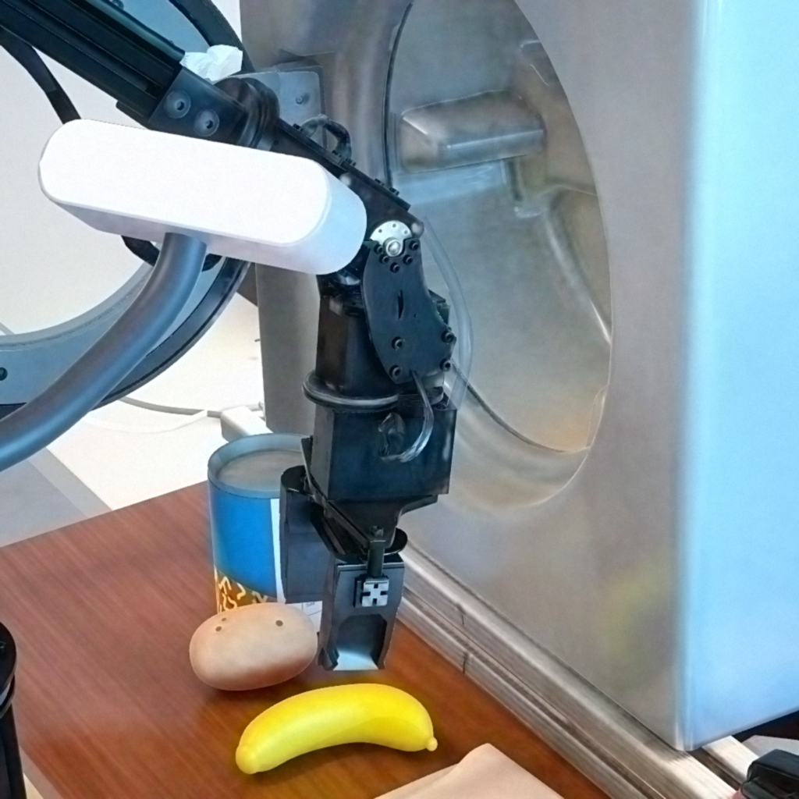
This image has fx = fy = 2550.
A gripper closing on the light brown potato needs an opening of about 3.9 centimeters.
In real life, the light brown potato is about 6.0 centimeters long.
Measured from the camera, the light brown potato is 118.4 centimeters away.
